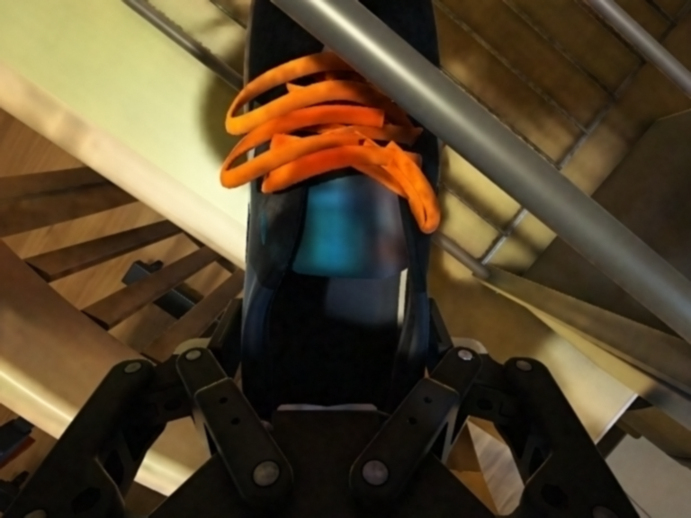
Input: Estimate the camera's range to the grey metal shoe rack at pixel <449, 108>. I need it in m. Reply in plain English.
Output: From the viewpoint of this photo, the grey metal shoe rack at pixel <449, 108> is 0.070 m away.
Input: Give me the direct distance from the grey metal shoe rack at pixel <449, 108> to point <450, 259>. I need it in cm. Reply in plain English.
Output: Point <450, 259> lies at a distance from the grey metal shoe rack at pixel <449, 108> of about 24.8 cm.
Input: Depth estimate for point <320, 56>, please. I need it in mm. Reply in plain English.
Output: Point <320, 56> is at a depth of 140 mm.
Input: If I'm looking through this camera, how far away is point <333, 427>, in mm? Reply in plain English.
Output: Point <333, 427> is at a depth of 103 mm.
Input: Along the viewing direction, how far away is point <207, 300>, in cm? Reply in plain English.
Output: In this image, the depth of point <207, 300> is roughly 37.9 cm.
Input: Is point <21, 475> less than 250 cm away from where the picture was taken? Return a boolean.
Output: True
